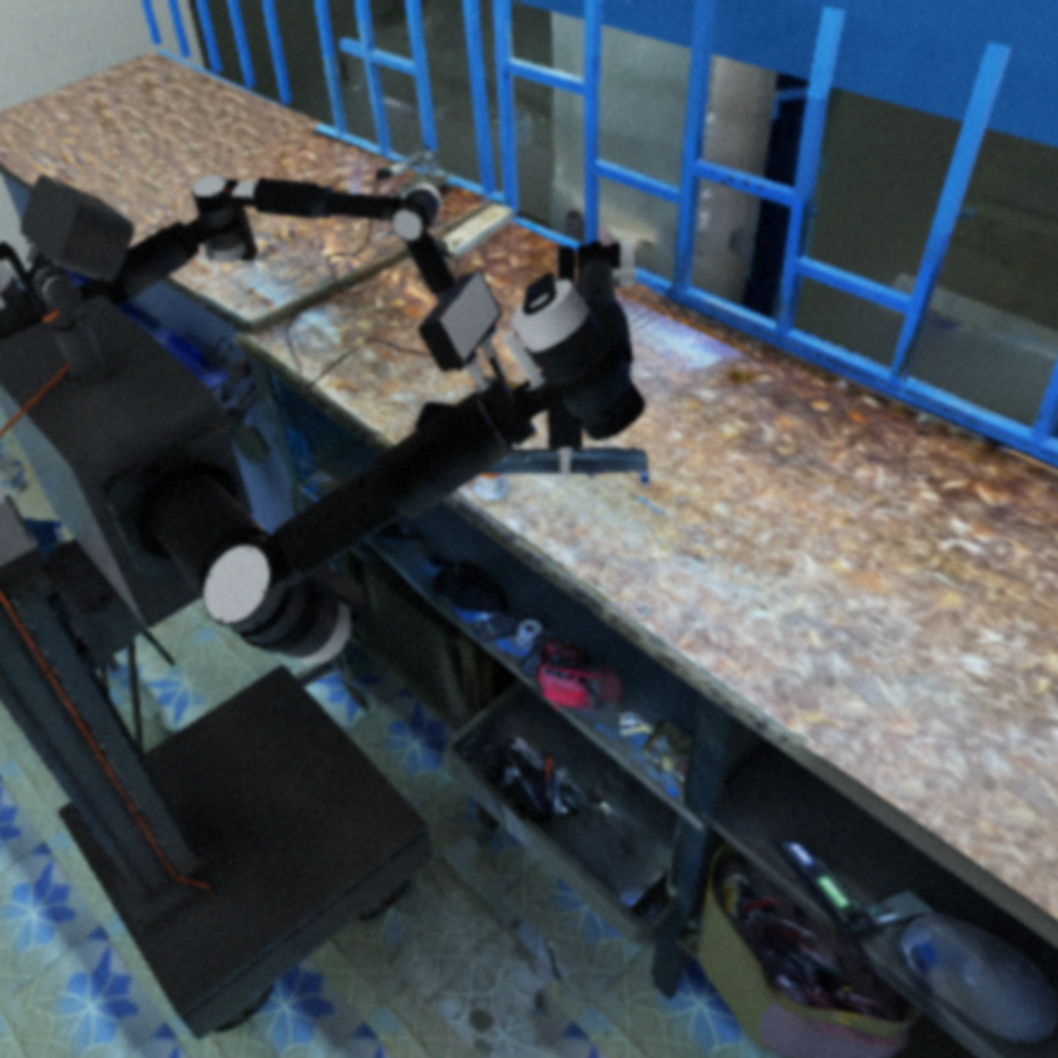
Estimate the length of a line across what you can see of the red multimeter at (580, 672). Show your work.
Real span ~ 12.6 cm
Opposite edges: (535, 672), (615, 672)
Span in pixels = 615 - 535 = 80 px
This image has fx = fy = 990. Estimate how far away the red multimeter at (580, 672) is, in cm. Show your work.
Distance from the camera = focal length * real span / span in pixels = 990 * 12.6 / 80 = 155.9 cm
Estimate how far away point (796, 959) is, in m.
1.404
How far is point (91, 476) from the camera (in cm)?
108.9
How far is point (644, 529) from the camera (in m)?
1.381
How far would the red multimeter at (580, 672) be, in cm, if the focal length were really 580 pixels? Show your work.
Distance from the camera = focal length * real span / span in pixels = 580 * 12.6 / 80 = 91.3 cm
